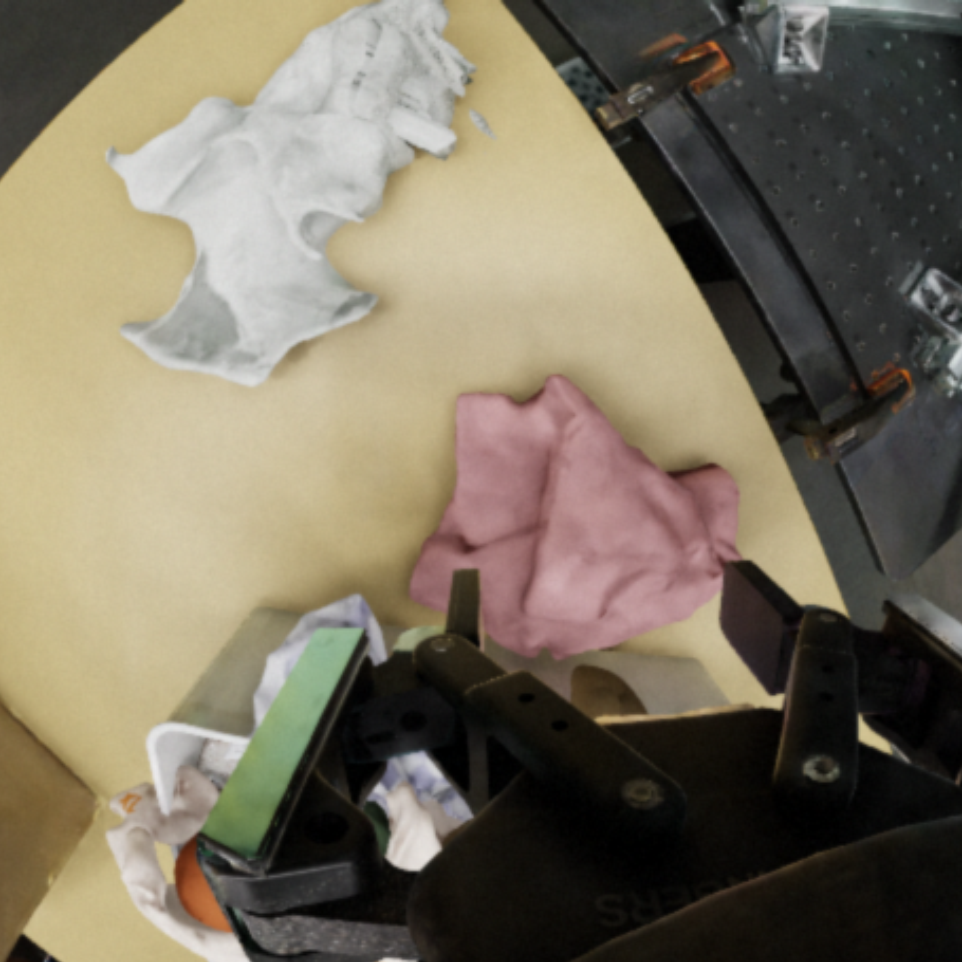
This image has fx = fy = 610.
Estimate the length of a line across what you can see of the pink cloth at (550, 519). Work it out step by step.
Real span ≈ 18.2 cm
Opposite edges: (456, 472), (708, 600)
Span in the image = √((708 - 456)² + (600 - 472)²) = 283 px
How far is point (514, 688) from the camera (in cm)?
9.4
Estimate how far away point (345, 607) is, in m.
0.323
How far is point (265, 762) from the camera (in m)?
0.075
